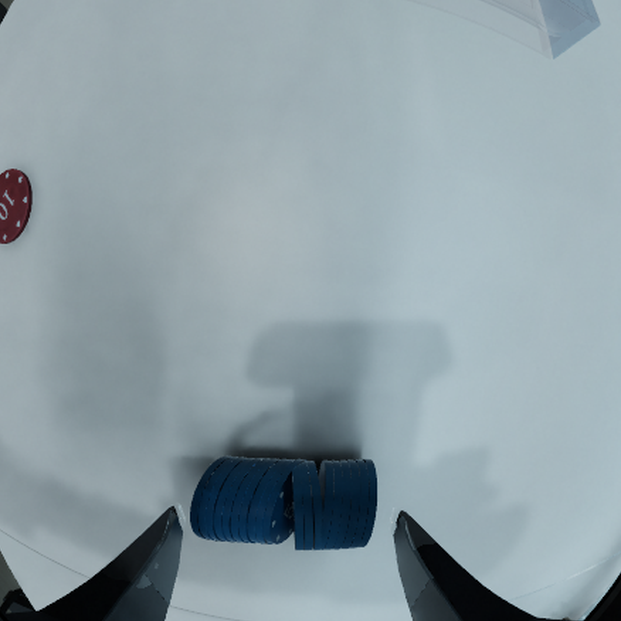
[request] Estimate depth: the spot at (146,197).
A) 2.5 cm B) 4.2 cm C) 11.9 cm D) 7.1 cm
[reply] C
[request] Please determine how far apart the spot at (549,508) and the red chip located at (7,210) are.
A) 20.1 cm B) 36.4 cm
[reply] B
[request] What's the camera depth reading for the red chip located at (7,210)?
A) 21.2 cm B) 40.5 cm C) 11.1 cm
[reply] C
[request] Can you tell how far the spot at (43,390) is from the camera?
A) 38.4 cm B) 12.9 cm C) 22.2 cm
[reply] B
